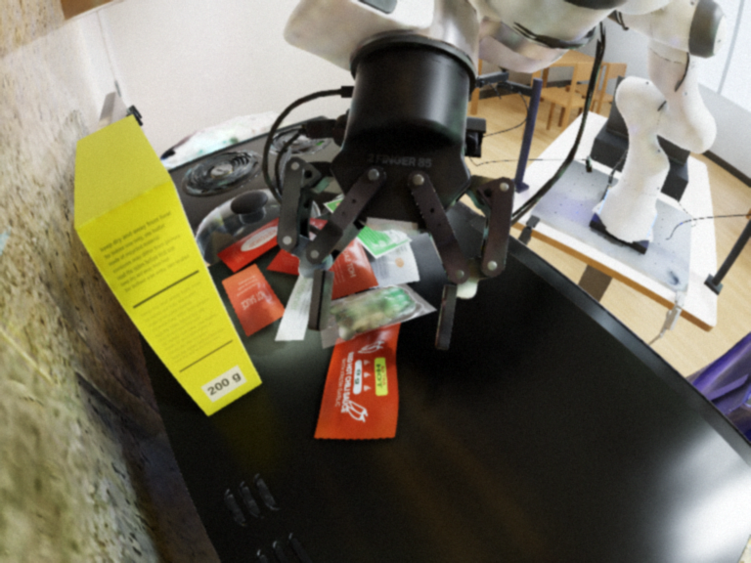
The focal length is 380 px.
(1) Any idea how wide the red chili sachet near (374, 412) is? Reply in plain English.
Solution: About 4.5 centimetres across.
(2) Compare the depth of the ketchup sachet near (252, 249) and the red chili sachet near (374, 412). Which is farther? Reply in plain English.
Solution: The ketchup sachet sits farther back.
